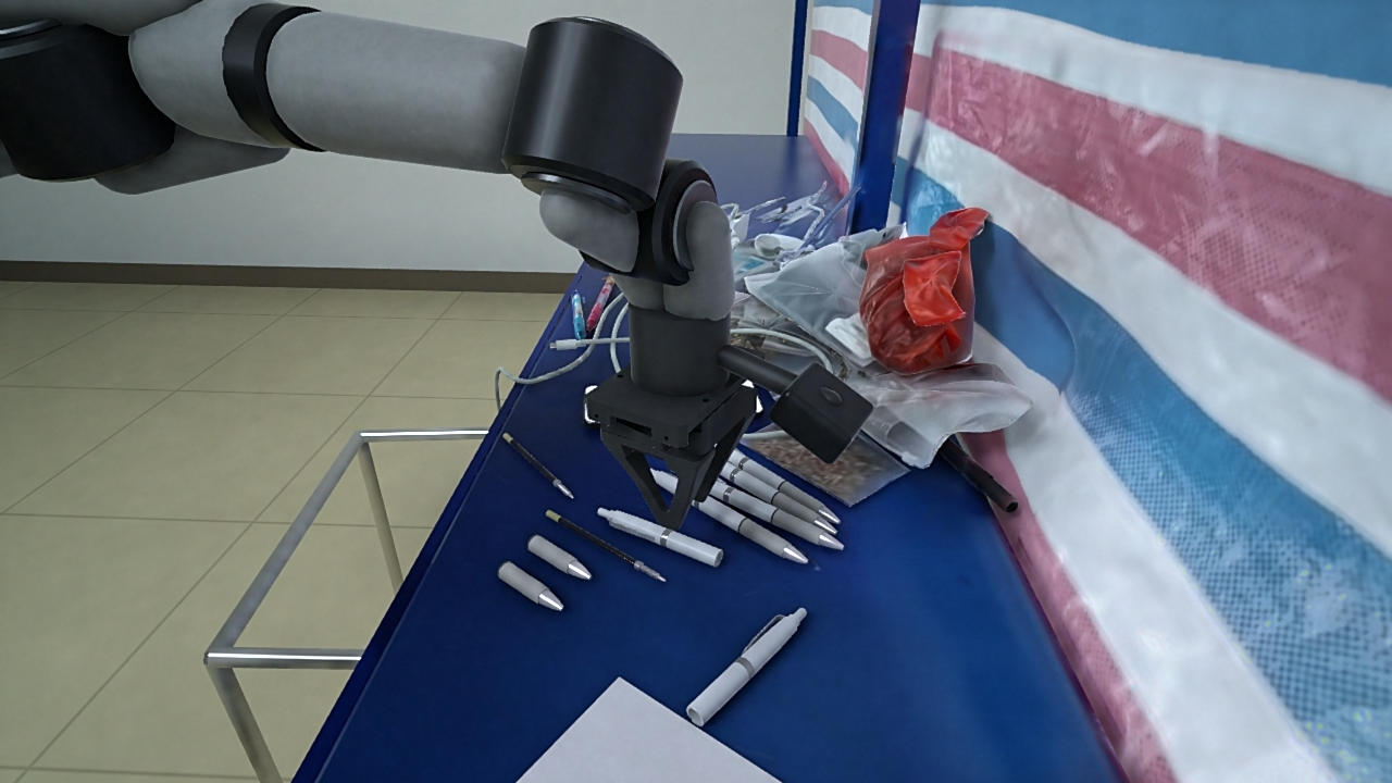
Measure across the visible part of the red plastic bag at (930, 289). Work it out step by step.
Physical size ≈ 10.2 cm
Edge pixels: (863, 281), (974, 295)
Apparent size = √((974 − 863)² + (295 − 281)²) = 112 px
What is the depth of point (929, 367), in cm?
58.9
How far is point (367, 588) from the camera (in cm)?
145.0
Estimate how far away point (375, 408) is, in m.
2.092
